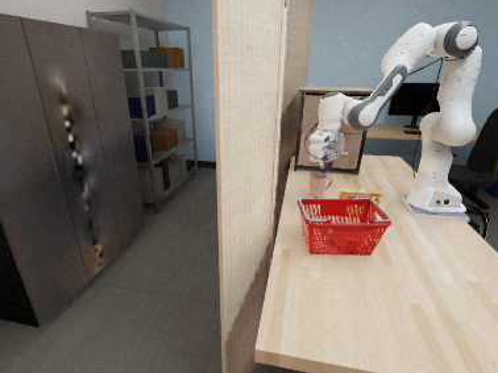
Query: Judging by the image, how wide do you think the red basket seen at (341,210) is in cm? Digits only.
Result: 27.3
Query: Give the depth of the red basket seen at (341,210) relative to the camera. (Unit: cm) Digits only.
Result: 112.6
